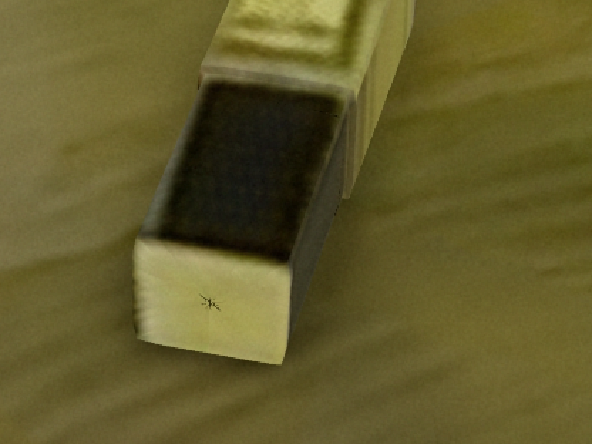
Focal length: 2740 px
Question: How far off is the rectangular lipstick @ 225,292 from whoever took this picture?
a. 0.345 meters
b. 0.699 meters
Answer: a

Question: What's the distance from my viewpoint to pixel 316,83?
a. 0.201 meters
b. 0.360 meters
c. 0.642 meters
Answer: b

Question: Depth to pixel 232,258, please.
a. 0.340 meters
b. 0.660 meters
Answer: a

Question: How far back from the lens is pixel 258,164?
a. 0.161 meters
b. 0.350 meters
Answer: b

